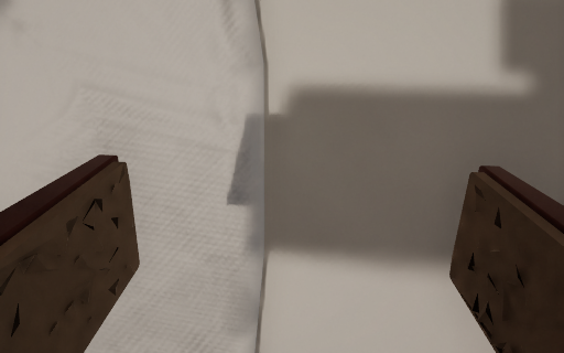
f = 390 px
[request] Depth of the surface at (23, 86) from the viewer? No need to be exact. Tell me briefly.
[reply] That's 4in.
[request] Depth comparison between the surface at (116, 150) and the surface at (17, 310): which is farther? Tell me briefly.
[reply] The surface at (116, 150) sits farther back.
[request] How far does the camera sit from the surface at (198, 238)? No need to be exact. Tell me briefly.
[reply] I'd estimate 4in.
[request] the depth at the surface at (169, 325)? No need to be exact. Tell me briefly.
[reply] 4in.
[request] Give me the range from the camera to the surface at (140, 52). No need to be exact. Tell me briefly.
[reply] Close to 4in.
[request] If you stretched a string from the surface at (100, 255) straight to the surface at (169, 325), how long would it be? No need to be exact. Tell me briefly.
[reply] The distance is about 2in.
